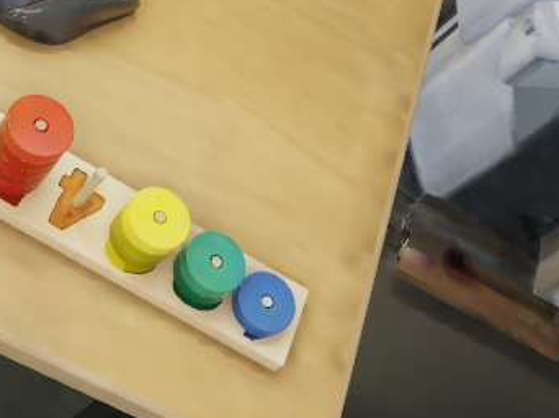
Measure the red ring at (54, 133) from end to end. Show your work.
Real size ≈ 3.7 cm
Endpoints: (12, 104), (62, 154)
Size in the image = √((62 - 12)² + (154 - 104)²) = 71 px
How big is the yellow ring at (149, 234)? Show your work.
Real size ≈ 3.9 cm
Endpoints: (132, 244), (179, 197)
Size in the image = √((179 - 132)² + (244 - 197)²) = 66 px
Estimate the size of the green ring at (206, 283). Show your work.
Real size ≈ 3.8 cm
Endpoints: (189, 241), (236, 288)
Size in the image = √((236 - 189)² + (288 - 241)²) = 66 px
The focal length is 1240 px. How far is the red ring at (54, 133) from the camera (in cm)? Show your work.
Distance = focal length · real size / size in the image = 1240 · 3.7 / 71 = 64.6 cm
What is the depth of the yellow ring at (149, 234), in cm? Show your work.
Distance = focal length · real size / size in the image = 1240 · 3.9 / 66 = 73.3 cm
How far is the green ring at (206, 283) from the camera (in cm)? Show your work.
Distance = focal length · real size / size in the image = 1240 · 3.8 / 66 = 71.4 cm
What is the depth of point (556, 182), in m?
1.659
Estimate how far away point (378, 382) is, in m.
1.654
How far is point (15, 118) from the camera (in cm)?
65.2
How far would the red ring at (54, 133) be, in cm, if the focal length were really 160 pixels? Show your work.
Distance = focal length · real size / size in the image = 160 · 3.7 / 71 = 8.3 cm
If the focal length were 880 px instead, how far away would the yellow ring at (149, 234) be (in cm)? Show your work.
Distance = focal length · real size / size in the image = 880 · 3.9 / 66 = 52.0 cm
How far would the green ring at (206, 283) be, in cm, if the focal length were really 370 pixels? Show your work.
Distance = focal length · real size / size in the image = 370 · 3.8 / 66 = 21.3 cm
